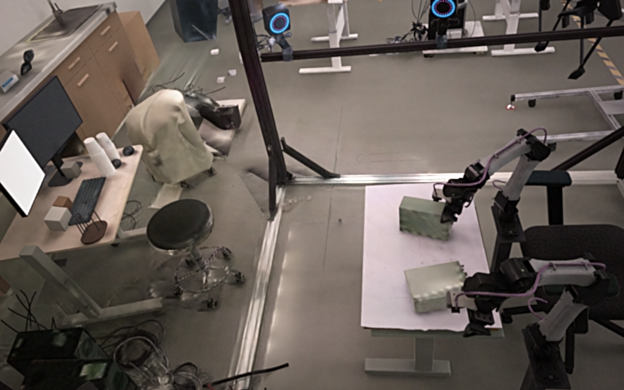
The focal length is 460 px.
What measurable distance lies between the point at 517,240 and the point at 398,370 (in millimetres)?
816

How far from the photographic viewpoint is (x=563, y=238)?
2057 mm

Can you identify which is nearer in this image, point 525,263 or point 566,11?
point 525,263

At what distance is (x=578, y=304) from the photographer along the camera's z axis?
4.192ft

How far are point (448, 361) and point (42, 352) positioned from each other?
1.908 m

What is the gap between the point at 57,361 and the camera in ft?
6.756

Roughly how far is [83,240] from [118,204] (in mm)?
263

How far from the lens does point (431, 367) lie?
2.089 metres

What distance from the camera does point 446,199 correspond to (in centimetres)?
181.9

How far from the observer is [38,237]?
2.309 meters

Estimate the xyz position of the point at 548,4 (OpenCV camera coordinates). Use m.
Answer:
(1.491, -1.202, 2.876)

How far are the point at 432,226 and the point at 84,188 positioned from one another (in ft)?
6.119

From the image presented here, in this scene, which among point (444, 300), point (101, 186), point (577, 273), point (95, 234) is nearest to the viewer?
point (577, 273)

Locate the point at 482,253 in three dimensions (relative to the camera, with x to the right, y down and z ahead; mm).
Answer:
(706, 241, 1888)

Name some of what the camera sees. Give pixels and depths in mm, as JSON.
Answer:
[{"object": "chair", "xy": [174, 148], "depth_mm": 3164}, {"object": "grey-green box", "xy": [430, 283], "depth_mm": 1722}, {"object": "stool", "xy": [168, 227], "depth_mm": 2339}]

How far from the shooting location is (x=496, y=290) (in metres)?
1.197

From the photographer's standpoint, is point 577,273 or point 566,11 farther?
point 566,11

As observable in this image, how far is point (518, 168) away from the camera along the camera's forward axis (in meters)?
1.786
